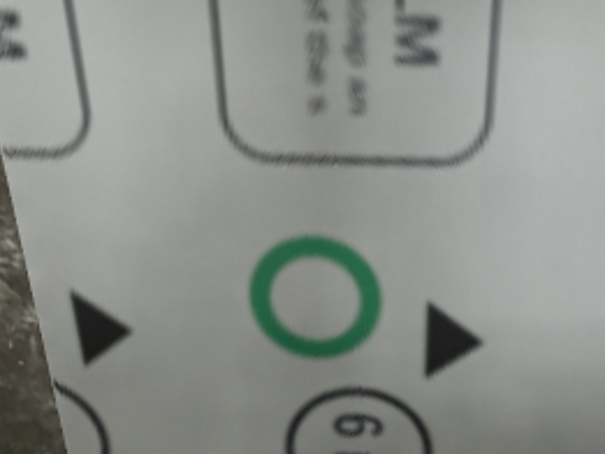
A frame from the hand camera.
**How far does the camera sit from the surface at (543, 374)? (Unit: metres) Round it. Number only.**
0.06

**Need depth of the surface at (323, 323) from the camera. (Unit: metres) Round it. Number only.**
0.06

**Tell me the distance between the camera and the surface at (188, 114). (Unit: metres) Round it. Number only.**
0.06

**Find the depth of the surface at (536, 448). (Unit: metres) Round it. Number only.**
0.07

**More than 0.027 meters between the camera and the surface at (283, 371)? Answer yes or no.**
Yes

